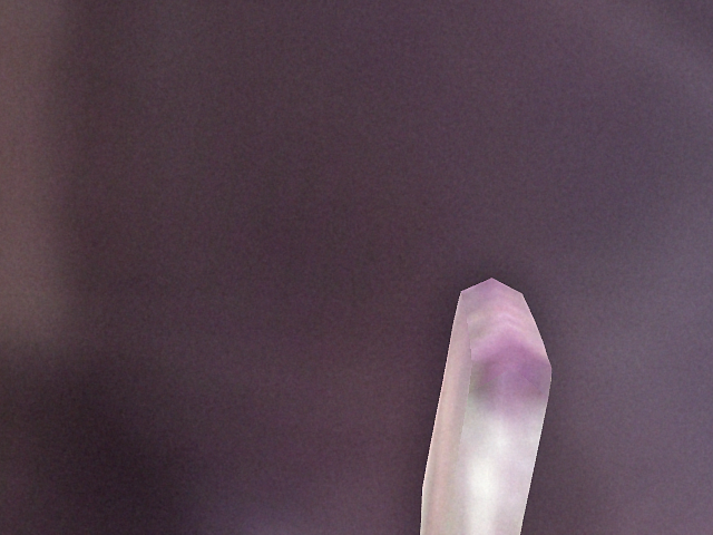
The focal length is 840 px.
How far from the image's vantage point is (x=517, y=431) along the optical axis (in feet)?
0.216

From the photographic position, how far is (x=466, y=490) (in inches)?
2.68

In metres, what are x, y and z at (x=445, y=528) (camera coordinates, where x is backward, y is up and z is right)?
(-0.070, -0.022, 0.007)

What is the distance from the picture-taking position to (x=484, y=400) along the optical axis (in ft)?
0.216

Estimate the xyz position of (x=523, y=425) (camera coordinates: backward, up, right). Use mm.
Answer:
(-66, -12, 13)

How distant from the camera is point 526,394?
2.56 inches

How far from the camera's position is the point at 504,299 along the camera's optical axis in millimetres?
79

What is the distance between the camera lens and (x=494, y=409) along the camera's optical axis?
65mm

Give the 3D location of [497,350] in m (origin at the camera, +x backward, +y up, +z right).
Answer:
(-0.067, -0.007, 0.011)

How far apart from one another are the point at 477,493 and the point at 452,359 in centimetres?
1.5

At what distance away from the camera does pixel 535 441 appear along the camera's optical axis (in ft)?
0.218

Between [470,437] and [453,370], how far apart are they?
0.033ft

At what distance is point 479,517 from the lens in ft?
0.222

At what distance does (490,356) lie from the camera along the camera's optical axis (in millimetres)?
67
